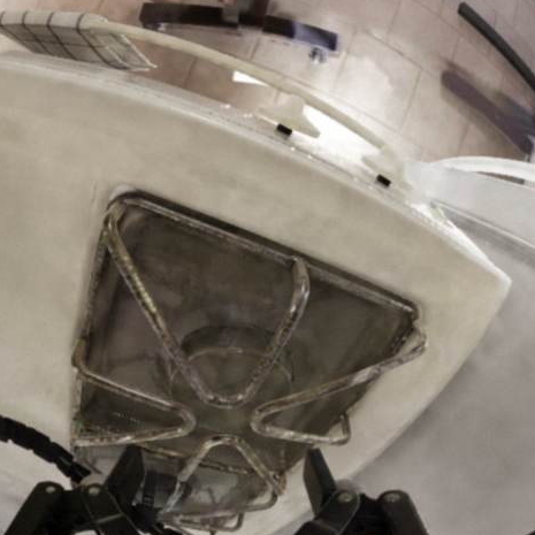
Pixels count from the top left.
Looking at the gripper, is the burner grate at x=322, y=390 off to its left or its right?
For the burner grate at x=322, y=390, it's right.
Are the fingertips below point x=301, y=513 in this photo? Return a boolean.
False.
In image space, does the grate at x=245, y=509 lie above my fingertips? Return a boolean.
False.
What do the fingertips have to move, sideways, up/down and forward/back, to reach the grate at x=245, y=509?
1.6cm to the right, 15.0cm down and 9.3cm forward.
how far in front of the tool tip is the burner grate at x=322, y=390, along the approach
Approximately 2.1cm.
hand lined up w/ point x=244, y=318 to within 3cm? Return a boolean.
False
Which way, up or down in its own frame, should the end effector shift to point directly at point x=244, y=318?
It's up in the gripper's frame.
